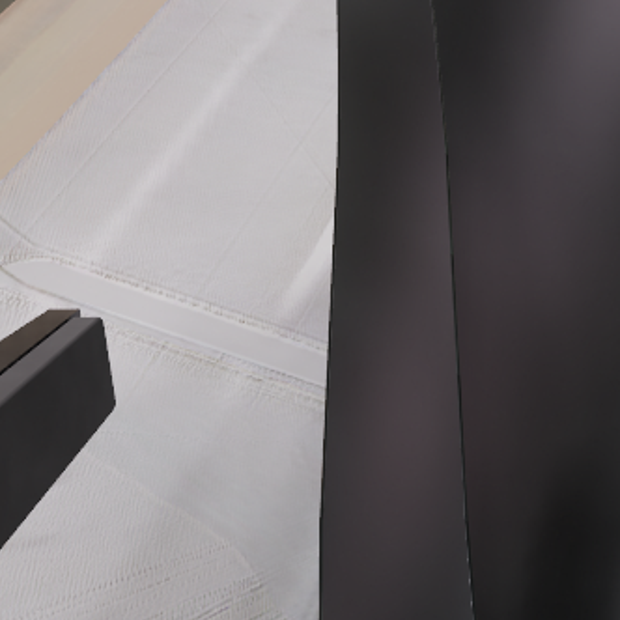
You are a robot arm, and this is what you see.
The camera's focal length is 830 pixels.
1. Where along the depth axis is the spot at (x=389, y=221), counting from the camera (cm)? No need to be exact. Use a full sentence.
The spot at (x=389, y=221) appears at a camera distance of 10 centimeters.
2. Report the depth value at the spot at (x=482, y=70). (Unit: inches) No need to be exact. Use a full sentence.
Seen from the camera, the spot at (x=482, y=70) lies at a depth of 7 inches.
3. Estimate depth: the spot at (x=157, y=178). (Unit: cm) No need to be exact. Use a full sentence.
The range from the camera to the spot at (x=157, y=178) is 38 centimeters.
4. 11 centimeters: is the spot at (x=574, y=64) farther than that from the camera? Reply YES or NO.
YES
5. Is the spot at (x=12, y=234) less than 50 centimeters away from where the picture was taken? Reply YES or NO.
YES
